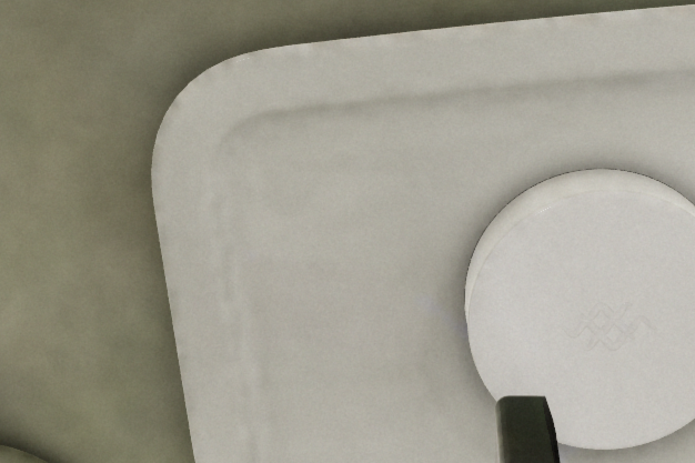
How far in front of the tool tip does the surface at [258, 408] sit along the gripper's axis, ignoring sideways offset in inches?
2.0 in.

Before grasping the surface at [258, 408], does the gripper need to go left? Return a boolean.
True

